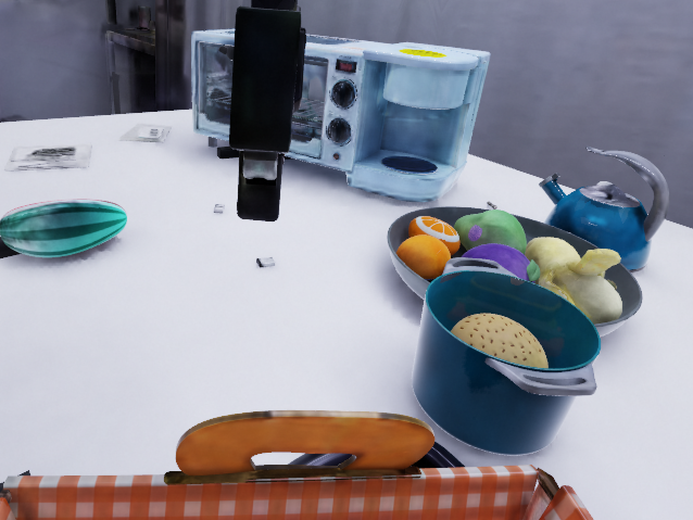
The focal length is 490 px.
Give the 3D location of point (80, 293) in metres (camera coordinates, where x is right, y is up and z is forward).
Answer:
(-0.250, -0.031, 0.439)

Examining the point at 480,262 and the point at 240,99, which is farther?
the point at 480,262

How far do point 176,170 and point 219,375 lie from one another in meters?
0.469

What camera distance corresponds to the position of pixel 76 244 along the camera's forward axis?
0.470m

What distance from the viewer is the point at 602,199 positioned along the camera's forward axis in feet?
2.044

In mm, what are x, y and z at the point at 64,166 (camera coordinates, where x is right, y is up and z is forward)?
(-432, 143, 698)

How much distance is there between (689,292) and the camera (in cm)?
60.4

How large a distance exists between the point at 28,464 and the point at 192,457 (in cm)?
21.5

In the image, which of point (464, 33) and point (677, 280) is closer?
point (677, 280)

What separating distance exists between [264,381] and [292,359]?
3.4 cm

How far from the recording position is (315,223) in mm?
641

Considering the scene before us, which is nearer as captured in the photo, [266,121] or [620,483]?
[266,121]

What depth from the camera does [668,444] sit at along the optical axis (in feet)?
1.278

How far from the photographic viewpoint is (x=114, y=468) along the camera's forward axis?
296 mm

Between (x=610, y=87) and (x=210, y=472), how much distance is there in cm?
133.7

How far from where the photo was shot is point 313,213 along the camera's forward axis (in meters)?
0.668

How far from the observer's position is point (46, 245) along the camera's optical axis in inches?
17.99
